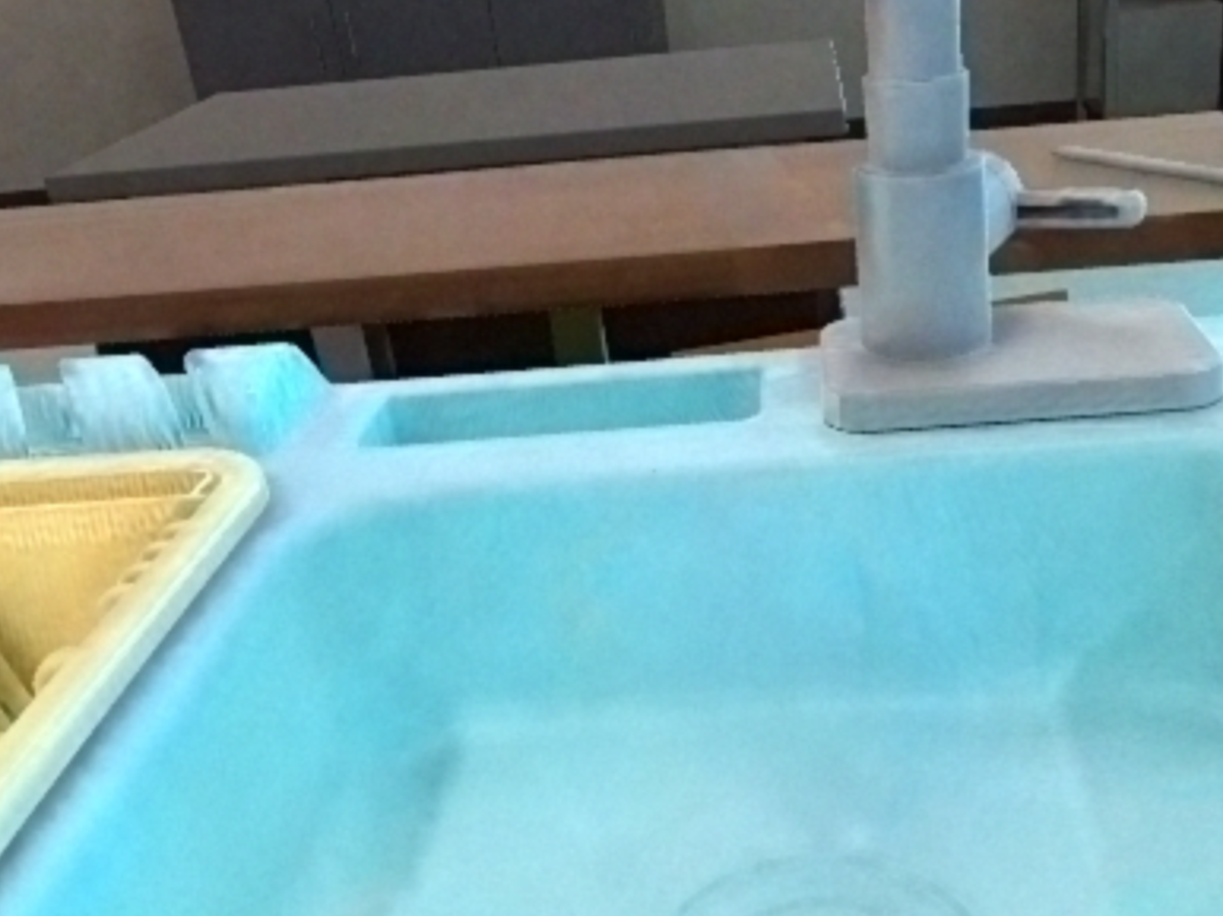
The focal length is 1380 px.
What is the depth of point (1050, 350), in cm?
30.1
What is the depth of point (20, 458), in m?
0.312
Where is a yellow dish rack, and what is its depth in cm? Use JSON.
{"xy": [58, 635], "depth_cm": 28.3}
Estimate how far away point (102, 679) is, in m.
0.217
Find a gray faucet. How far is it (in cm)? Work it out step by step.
Location: (1050, 375)
Endpoints: (821, 378), (1219, 348)
Apparent span = sqrt((1219 - 821)^2 + (378 - 348)^2) = 399 px
Real span: about 8.5 cm
Distance from the camera = focal length * real span / apparent span = 1380 * 8.5 / 399 = 29.4 cm
